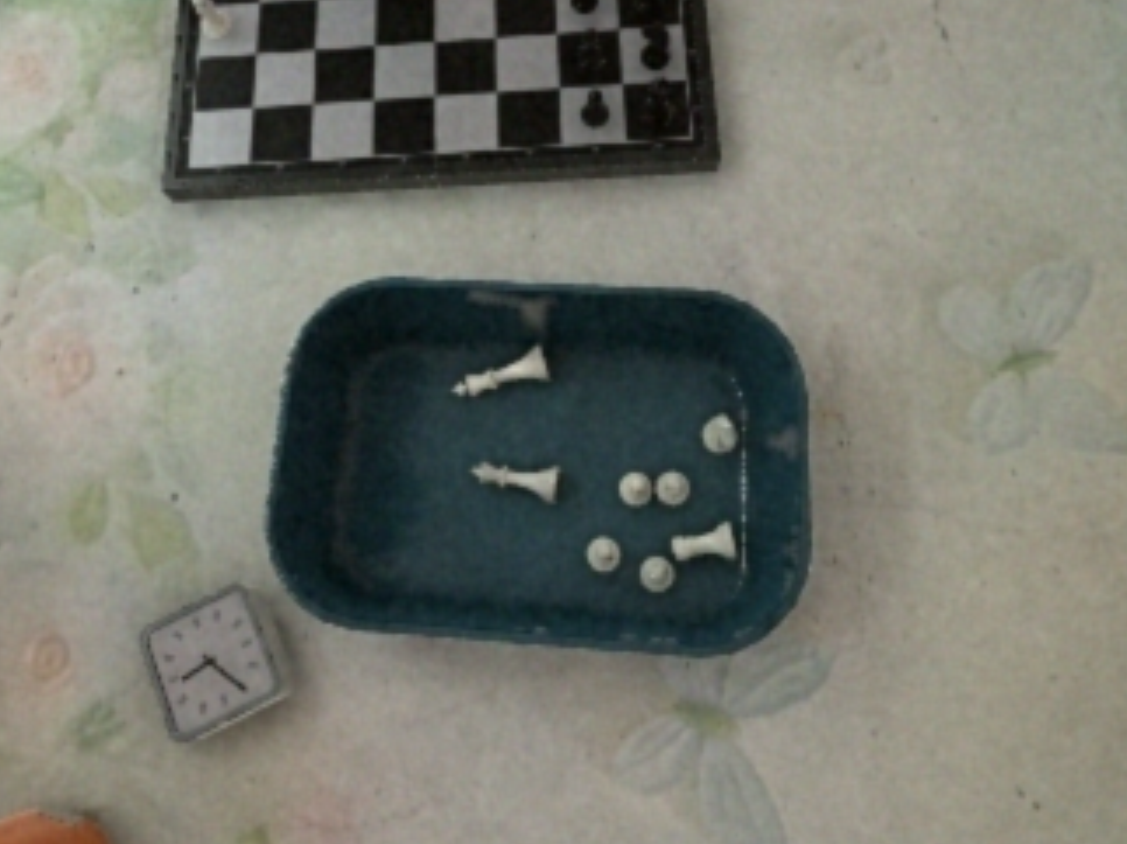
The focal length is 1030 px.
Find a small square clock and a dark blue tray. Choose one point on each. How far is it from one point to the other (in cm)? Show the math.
Small square clock: at (204, 646), depth ≈ 49.5 cm
Dark blue tray: at (355, 513), depth ≈ 52.7 cm
Offset in the image plane ≈ 8.9 cm
Depth offset = 52.7 - 49.5 = 3.2 cm
Straight-line distance = √(offset in the image plane² + depth offset²) = √(8.9² + 3.2²) = 9.5 cm
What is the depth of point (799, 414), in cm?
45.9
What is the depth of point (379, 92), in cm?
58.9
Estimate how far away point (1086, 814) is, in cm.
45.8
